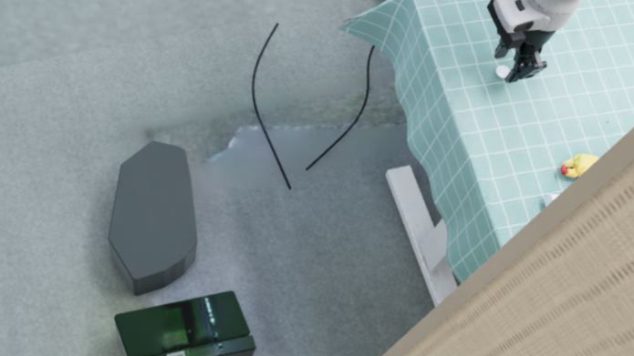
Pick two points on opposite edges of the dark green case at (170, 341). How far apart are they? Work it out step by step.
Actual size ≈ 30.5 cm
Edge pixels: (123, 351), (248, 325)
Size in pixels = sqrt((248 - 123)^2 + (351 - 325)^2) = 128 px
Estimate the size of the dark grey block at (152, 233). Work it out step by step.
Actual size ≈ 37.5 cm
Edge pixels: (143, 147), (158, 289)
Size in pixels = sqrt((158 - 143)^2 + (289 - 147)^2) = 143 px
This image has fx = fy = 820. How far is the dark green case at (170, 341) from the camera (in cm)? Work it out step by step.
Distance = focal length * actual size / size in pixels = 820 * 30.5 / 128 = 195.4 cm
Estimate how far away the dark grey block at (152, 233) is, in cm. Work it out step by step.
Distance = focal length * actual size / size in pixels = 820 * 37.5 / 143 = 215.0 cm
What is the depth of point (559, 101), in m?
1.566
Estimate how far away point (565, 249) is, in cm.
105.9
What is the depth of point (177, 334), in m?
1.973
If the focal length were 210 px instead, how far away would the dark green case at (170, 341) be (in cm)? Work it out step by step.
Distance = focal length * actual size / size in pixels = 210 * 30.5 / 128 = 50.0 cm
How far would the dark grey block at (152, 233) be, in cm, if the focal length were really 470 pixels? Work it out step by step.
Distance = focal length * actual size / size in pixels = 470 * 37.5 / 143 = 123.3 cm
